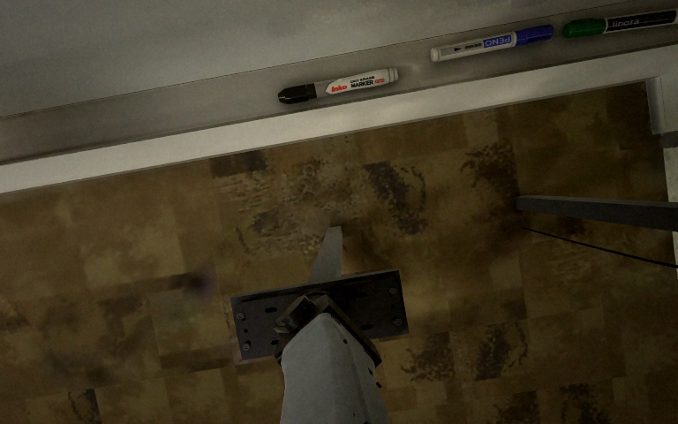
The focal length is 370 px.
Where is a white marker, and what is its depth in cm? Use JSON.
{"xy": [380, 76], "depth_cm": 42.1}
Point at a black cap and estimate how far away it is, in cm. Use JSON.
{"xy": [300, 90], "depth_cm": 42.3}
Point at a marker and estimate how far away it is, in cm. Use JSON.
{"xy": [659, 15], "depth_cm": 41.3}
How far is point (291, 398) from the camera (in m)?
0.223
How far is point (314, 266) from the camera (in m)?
0.658
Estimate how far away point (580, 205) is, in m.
0.886
